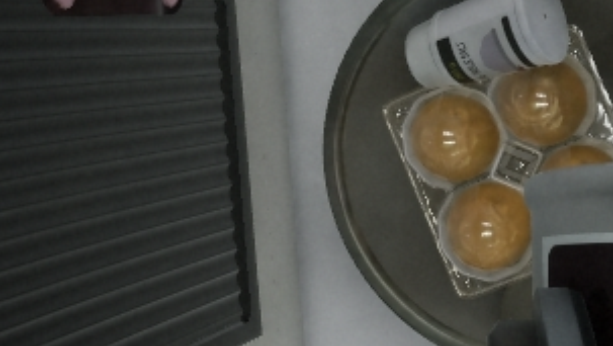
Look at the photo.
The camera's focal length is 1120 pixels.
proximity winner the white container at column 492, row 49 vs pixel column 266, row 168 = white container at column 492, row 49
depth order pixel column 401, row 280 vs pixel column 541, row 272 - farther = pixel column 401, row 280
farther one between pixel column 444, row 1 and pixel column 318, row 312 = pixel column 318, row 312
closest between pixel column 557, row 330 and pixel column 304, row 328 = pixel column 557, row 330
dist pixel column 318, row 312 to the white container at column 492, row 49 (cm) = 22.5
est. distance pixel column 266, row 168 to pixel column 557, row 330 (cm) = 48.8
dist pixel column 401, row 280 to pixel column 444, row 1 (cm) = 13.8
